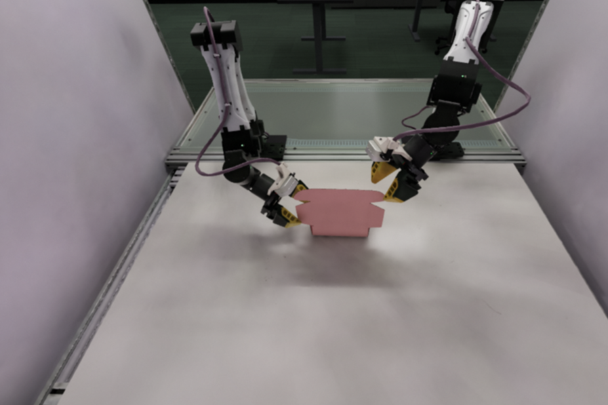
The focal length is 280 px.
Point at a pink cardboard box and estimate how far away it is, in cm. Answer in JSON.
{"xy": [336, 209], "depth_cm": 66.9}
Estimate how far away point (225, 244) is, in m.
0.741
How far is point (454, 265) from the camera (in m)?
0.693
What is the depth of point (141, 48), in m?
0.857
